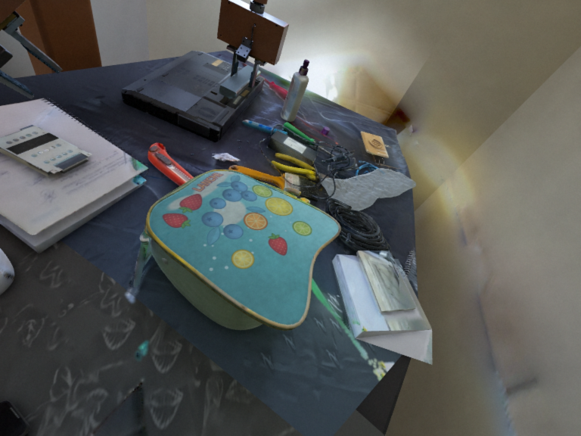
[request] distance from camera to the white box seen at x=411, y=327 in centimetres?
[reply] 48.8 centimeters
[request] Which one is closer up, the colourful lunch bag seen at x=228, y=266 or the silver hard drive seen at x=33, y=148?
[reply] the colourful lunch bag
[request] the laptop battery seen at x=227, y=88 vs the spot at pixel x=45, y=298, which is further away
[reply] the laptop battery seen at x=227, y=88
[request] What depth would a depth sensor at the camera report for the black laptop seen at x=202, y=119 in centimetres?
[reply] 65.0 centimeters
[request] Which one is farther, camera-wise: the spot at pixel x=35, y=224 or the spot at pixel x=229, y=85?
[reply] the spot at pixel x=229, y=85
